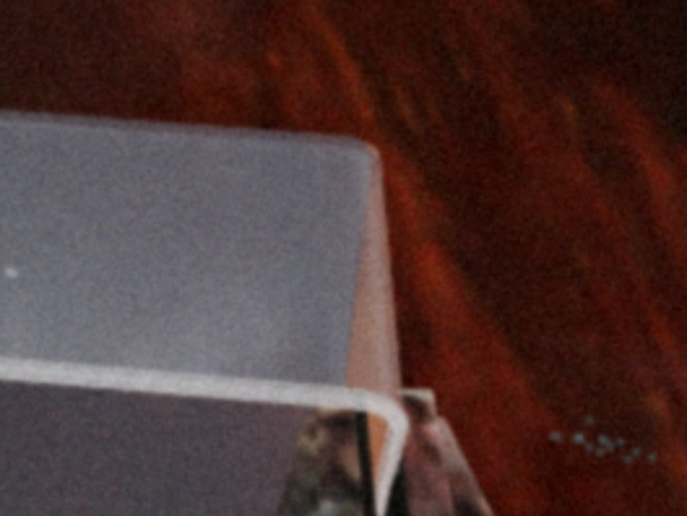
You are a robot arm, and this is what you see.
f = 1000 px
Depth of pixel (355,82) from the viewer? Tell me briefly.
The picture puts pixel (355,82) at a depth of 228 millimetres.
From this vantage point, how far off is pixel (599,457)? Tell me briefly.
The depth at pixel (599,457) is 220 millimetres.
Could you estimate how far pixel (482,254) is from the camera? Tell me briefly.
From the lens, pixel (482,254) is about 224 millimetres away.
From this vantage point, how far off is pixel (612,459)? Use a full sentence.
The estimated depth of pixel (612,459) from the camera is 220 millimetres.
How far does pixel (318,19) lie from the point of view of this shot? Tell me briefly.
The depth of pixel (318,19) is 229 millimetres.
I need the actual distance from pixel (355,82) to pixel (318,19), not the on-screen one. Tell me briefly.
The distance separating pixel (355,82) and pixel (318,19) is roughly 17 millimetres.
